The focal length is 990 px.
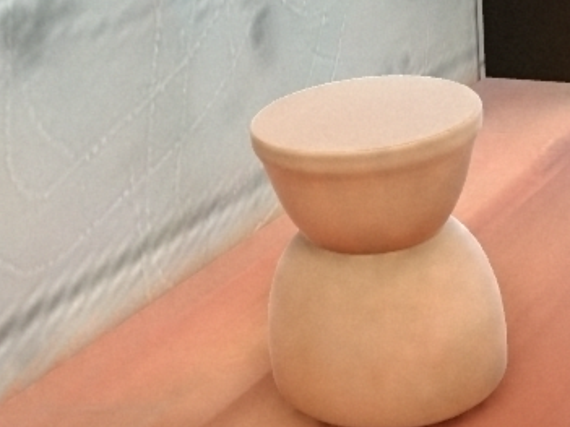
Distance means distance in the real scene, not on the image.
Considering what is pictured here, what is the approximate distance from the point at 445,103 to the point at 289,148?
3.0 centimetres

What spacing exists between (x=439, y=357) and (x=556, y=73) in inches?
7.68

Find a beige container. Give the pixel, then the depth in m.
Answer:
(361, 284), 0.172 m

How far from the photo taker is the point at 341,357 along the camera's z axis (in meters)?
0.174

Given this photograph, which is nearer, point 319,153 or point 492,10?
point 319,153

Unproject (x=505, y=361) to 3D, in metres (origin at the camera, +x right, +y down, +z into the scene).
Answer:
(0.042, 0.028, 0.189)

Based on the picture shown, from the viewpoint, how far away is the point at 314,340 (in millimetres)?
176

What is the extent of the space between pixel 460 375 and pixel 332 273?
2.9 cm

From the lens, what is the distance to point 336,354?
174 mm

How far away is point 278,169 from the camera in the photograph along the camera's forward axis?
16.8cm

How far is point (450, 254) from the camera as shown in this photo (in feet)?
0.580

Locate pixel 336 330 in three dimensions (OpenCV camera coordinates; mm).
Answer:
(9, 21, 173)

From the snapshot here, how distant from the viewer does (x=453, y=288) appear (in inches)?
6.86

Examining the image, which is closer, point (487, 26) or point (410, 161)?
point (410, 161)

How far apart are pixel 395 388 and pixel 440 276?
2.1 centimetres

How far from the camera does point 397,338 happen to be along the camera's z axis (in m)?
0.171

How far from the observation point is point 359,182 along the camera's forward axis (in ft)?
0.530
